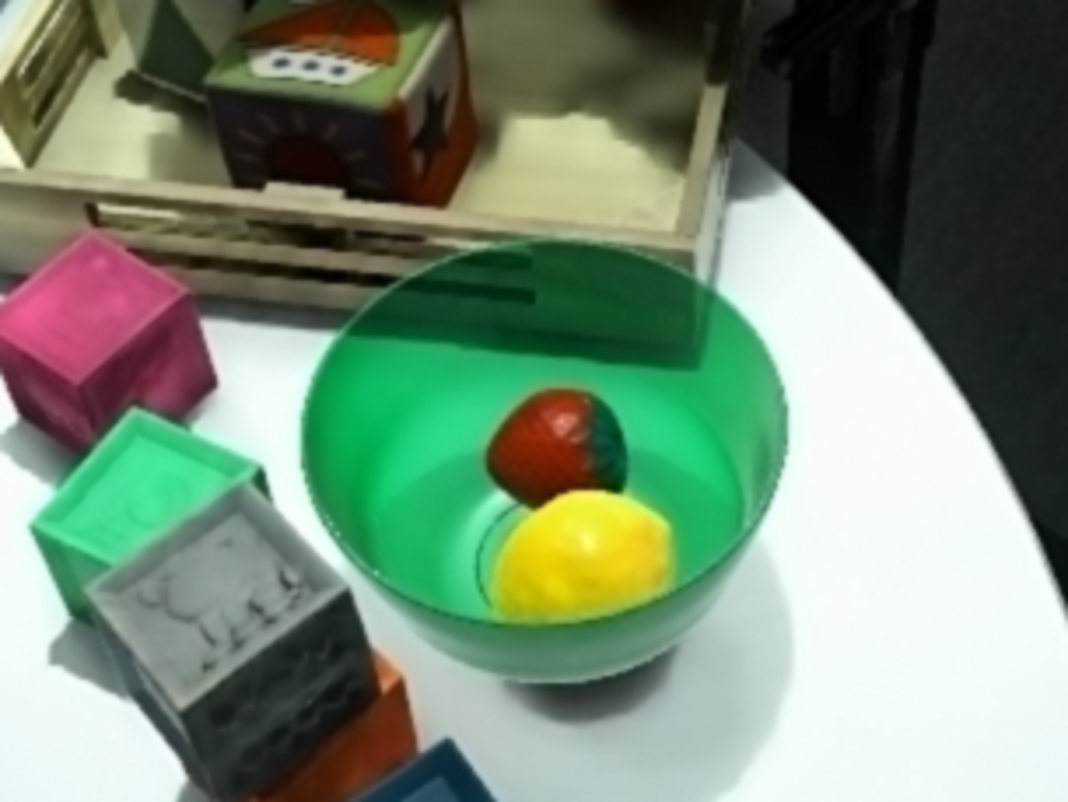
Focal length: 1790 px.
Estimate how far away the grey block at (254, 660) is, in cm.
50.9
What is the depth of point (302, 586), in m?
0.491
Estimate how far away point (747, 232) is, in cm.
72.9
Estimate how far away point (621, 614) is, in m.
0.505
